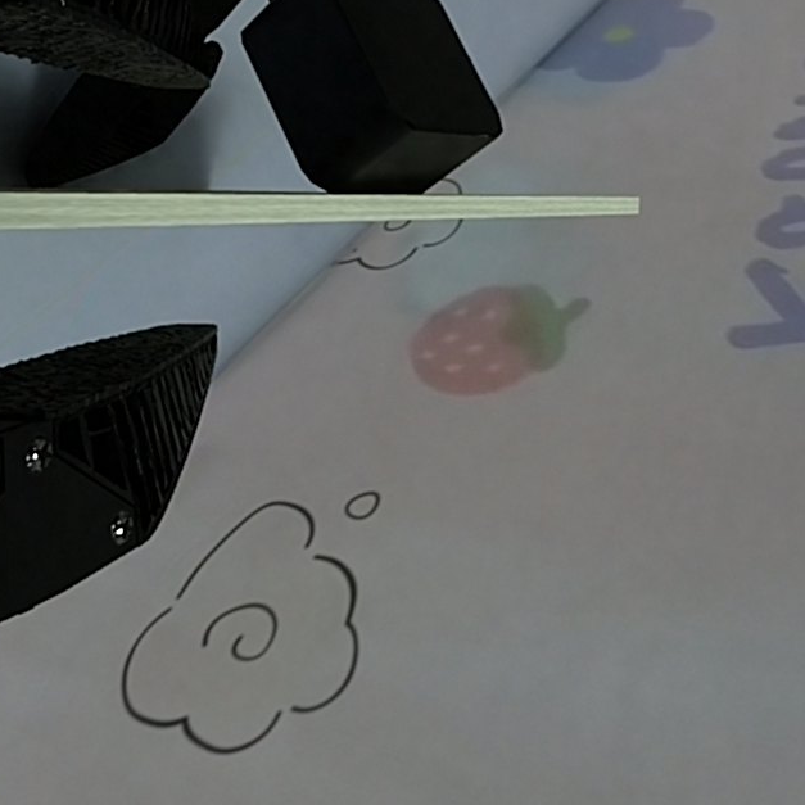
Measured only along the gripper's pointing direction, how far away from the fingertips is the cream wooden board at pixel (302, 207), in millimetres?
7 mm
Measured only along the gripper's pointing direction, how far away from the fingertips is the point at (471, 167)?
(A) 2792 mm (B) 383 mm (C) 1440 mm (D) 743 mm
B
Measured only along the gripper's pointing direction, how far away from the fingertips is the point at (792, 598)?
(A) 203 mm (B) 121 mm
B
Measured only along the gripper's pointing direction, how far away from the fingertips is the point at (597, 116)?
(A) 924 mm (B) 1405 mm (C) 399 mm (D) 607 mm
C
What's the vertical misalignment between the gripper heading and the point at (471, 167), seen in the wrist cam, in millimetres?
up: 20 mm
Could you work out how far sideways the hand has to go to line up with the cream wooden board at pixel (302, 207), in millimetres?
right: 19 mm
sideways move needed to align with the point at (792, 598)?
(A) right: 137 mm (B) left: 137 mm
A
left or right of the gripper, the point at (597, 116)?
(A) right (B) left
A
